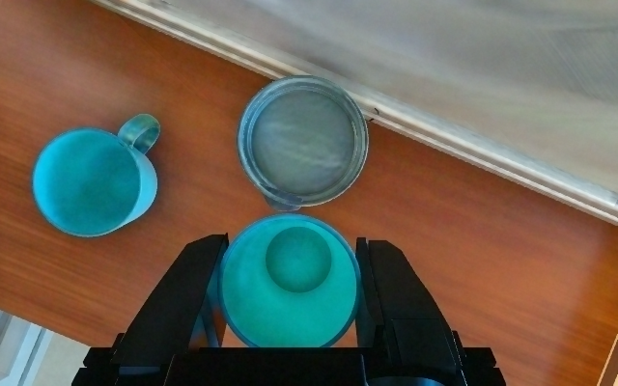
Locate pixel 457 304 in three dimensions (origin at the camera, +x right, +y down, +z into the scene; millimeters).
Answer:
(96, 72, 252)

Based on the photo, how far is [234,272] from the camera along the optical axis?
0.397 feet

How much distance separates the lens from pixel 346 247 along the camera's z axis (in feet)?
0.36

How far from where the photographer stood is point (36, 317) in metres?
0.25

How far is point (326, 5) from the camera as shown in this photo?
163 millimetres

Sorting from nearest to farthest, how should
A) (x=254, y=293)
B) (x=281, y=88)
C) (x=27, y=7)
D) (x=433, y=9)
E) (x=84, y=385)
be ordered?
(x=84, y=385), (x=254, y=293), (x=433, y=9), (x=281, y=88), (x=27, y=7)

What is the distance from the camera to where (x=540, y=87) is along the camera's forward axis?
14.6 cm

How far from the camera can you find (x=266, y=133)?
0.653 ft

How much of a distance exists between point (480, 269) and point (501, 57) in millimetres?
149

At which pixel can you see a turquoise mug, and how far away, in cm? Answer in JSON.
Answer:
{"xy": [110, 185], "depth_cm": 24.5}

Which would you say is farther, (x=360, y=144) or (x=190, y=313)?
(x=360, y=144)

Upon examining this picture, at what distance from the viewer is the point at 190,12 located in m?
0.20

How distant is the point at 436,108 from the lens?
0.20 m

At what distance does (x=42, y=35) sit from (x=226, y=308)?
23.8 centimetres

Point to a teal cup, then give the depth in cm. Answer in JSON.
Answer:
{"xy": [316, 289], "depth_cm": 15.7}

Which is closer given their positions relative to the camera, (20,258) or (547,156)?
(547,156)

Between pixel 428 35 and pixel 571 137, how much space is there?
0.246 feet

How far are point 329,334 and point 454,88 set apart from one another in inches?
4.52

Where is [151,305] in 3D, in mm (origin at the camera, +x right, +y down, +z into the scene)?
(-39, 28, 96)
